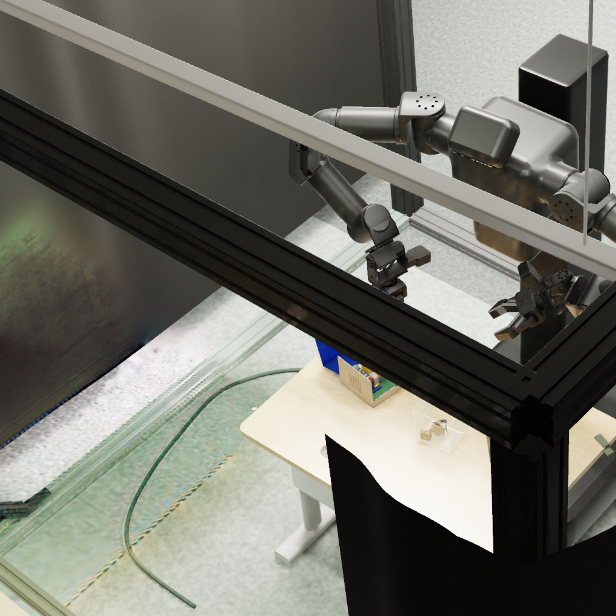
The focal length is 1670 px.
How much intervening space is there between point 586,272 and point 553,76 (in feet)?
2.20

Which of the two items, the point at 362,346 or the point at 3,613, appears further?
the point at 3,613

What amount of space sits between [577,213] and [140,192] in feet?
4.70

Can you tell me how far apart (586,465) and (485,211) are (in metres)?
1.64

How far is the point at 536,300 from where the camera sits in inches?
160.28

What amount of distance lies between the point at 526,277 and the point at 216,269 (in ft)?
5.14

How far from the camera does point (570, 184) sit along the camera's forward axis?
382.5cm

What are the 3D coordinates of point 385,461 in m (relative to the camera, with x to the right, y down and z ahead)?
(0.195, 0.387, 4.218)

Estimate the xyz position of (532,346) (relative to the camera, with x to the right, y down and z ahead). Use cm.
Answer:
(61.6, 10.5, 459.3)

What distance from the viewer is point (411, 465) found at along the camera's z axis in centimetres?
420.0

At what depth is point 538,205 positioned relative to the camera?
154.64 inches

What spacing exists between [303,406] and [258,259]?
1886mm

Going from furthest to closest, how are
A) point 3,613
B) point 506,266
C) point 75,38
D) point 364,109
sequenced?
point 506,266 > point 364,109 > point 3,613 > point 75,38

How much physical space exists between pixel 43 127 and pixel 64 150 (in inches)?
3.13

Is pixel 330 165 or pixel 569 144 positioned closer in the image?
pixel 569 144

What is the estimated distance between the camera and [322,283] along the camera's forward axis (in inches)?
97.10

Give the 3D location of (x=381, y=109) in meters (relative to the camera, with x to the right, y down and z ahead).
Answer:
(0.179, -0.484, 4.091)

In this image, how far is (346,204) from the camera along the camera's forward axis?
4.16 metres

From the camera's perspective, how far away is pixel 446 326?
2.38m

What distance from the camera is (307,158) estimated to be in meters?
4.11

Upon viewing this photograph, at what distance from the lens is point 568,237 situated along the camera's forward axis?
2587 millimetres

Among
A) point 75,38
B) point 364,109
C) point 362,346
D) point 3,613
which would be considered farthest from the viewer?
point 364,109

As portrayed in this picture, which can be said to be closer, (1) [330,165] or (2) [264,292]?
(2) [264,292]
